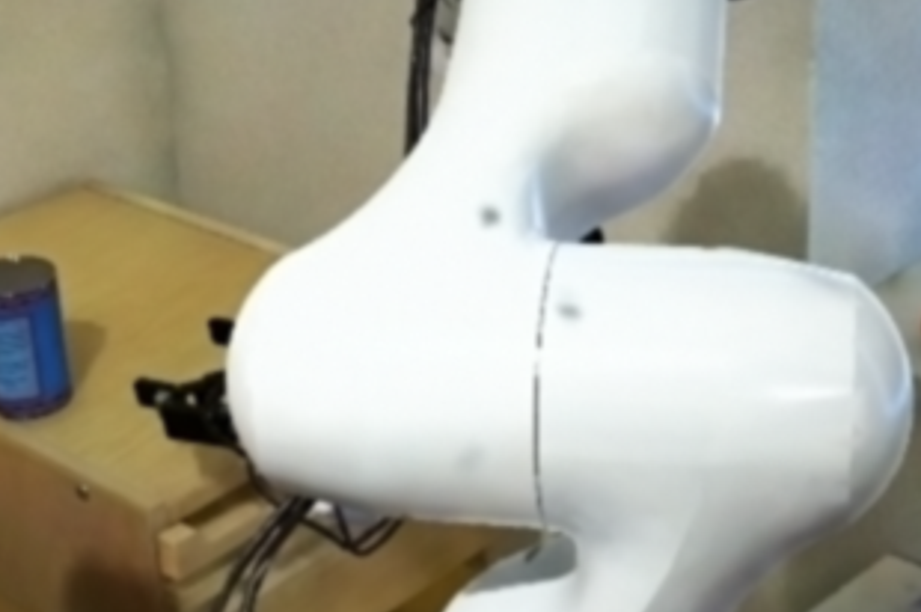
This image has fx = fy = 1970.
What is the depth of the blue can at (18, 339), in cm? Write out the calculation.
True span ≈ 13.3 cm
Edge pixels: (7, 258), (30, 418)
Apparent span = √((30 − 7)² + (418 − 258)²) = 162 px
Distance = focal length × true span / apparent span = 1970 × 13.3 / 162 = 161.7 cm
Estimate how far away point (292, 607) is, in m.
1.577
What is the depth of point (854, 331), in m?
0.689
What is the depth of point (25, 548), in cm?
162.4
